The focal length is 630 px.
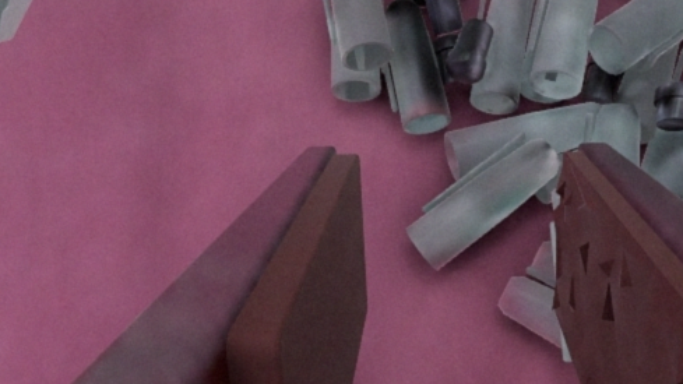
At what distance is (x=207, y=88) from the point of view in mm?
149

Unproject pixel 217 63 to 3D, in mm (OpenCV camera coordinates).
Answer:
(-27, -29, 151)

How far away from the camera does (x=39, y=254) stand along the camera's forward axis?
141mm

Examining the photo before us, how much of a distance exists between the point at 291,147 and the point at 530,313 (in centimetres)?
6.3

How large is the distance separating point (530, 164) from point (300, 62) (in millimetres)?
60

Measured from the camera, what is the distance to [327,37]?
151 millimetres

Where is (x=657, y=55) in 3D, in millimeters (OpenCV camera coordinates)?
(61, -27, 116)

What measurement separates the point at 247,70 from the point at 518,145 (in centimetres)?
6.4

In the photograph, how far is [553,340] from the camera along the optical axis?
119 millimetres

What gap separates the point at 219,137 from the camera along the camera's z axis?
14.5cm

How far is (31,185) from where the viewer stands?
0.146 metres

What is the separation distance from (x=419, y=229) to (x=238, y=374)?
0.296 feet

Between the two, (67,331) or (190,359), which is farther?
(67,331)

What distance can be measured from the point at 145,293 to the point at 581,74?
10.0cm

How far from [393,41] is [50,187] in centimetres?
8.0

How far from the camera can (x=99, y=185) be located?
144mm

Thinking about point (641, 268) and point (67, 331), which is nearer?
point (641, 268)

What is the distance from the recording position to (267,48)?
0.151 meters

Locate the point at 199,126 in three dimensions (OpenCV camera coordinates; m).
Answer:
(-0.031, -0.014, 0.147)

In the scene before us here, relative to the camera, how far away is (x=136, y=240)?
140 millimetres
